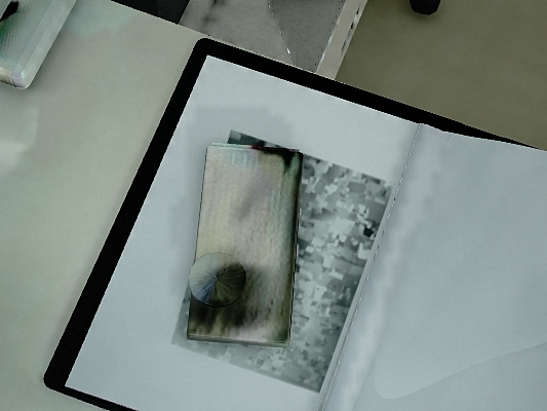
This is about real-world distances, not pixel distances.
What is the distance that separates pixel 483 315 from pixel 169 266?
0.241 meters

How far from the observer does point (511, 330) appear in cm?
97.1

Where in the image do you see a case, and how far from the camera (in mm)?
(0, 57), 1040 mm

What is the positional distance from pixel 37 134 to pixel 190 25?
2.084 feet

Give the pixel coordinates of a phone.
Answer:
(246, 180)

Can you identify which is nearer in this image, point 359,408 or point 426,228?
point 359,408

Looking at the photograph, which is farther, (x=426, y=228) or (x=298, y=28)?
(x=298, y=28)

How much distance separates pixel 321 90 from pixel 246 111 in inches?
2.56

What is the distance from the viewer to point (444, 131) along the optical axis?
105.9cm

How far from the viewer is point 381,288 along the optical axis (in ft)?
3.258

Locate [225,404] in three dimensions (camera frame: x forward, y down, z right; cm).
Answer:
(95.8, 14.6, -3.5)

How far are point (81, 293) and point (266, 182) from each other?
166 millimetres

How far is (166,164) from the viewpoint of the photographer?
1.036 meters

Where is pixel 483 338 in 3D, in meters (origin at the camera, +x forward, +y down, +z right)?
(0.969, 0.099, 0.156)

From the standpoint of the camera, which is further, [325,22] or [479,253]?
[325,22]

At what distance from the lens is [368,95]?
1.071 metres

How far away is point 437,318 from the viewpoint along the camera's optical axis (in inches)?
38.57

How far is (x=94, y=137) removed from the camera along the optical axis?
1.050 meters

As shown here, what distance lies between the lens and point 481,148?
41.05 inches
